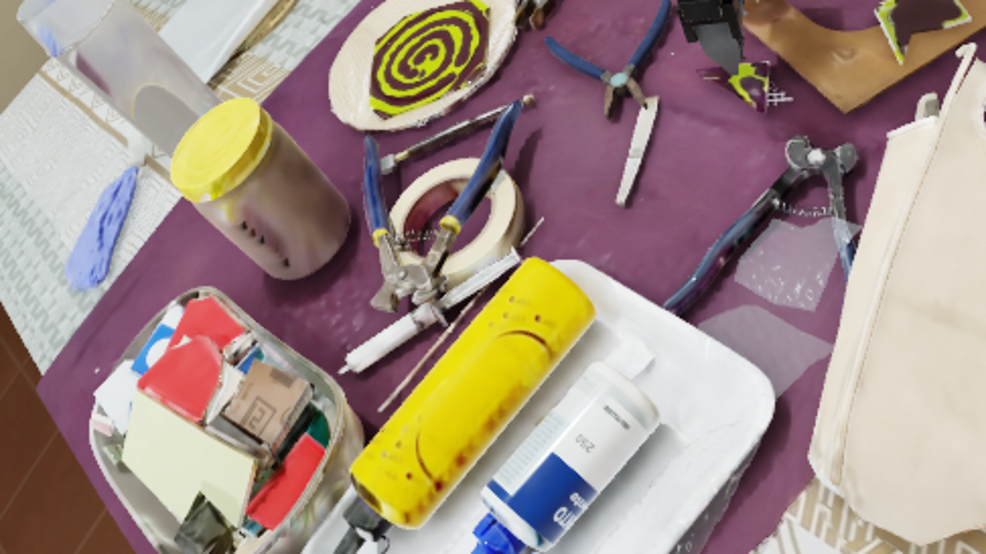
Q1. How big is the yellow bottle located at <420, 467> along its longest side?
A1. 18.3 cm

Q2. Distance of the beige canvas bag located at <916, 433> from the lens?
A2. 41.4 cm

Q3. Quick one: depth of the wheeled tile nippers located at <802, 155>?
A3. 57.5 cm

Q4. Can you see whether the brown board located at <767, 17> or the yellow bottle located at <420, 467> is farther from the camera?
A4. The brown board

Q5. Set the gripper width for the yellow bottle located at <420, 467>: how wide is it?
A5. 5.7 cm

